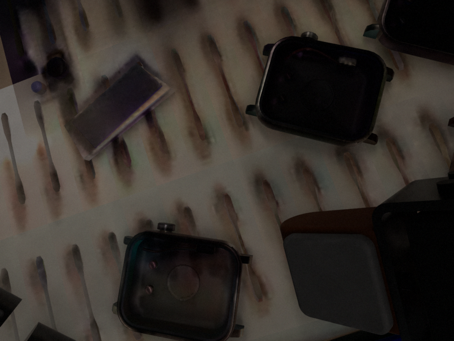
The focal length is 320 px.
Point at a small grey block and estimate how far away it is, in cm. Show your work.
Position in the image: (82, 130)
Opposite edges: (74, 142), (155, 77)
Size in pixels = sqrt((155 - 74)**2 + (142 - 77)**2) = 104 px
Physical size ~ 4.4 cm
Depth = focal length * physical size / size in pixels = 320 * 4.4 / 104 = 13.5 cm
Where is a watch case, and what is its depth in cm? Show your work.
Position in the image: (173, 291)
Opposite edges: (122, 273), (239, 292)
Size in pixels = sqrt((239 - 122)**2 + (292 - 273)**2) = 119 px
Physical size ~ 4.5 cm
Depth = focal length * physical size / size in pixels = 320 * 4.5 / 119 = 12.1 cm
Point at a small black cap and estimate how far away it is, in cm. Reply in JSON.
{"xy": [61, 68], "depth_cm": 14.0}
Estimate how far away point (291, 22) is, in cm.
13.5
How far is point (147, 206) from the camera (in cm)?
13.1
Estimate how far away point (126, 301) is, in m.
0.120
